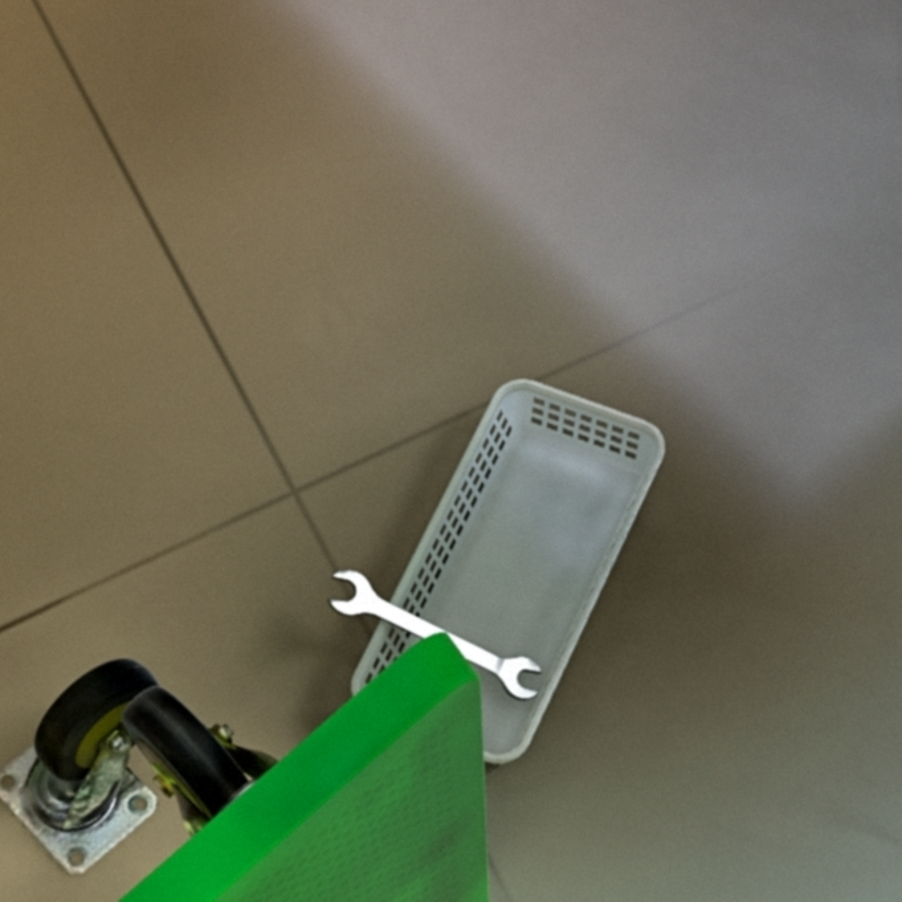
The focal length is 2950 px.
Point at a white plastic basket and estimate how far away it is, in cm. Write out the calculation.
Pixel: (527, 502)
Opposite edges: (427, 526), (594, 604)
Size in pixels = sqrt((594 - 427)^2 + (604 - 526)^2) = 184 px
Physical size: about 13.0 cm
Depth = focal length * physical size / size in pixels = 2950 * 13.0 / 184 = 208.4 cm
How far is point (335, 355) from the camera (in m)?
2.18
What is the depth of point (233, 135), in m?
2.29
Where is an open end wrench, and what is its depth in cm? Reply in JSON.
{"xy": [489, 664], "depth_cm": 202.1}
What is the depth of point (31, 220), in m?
2.26
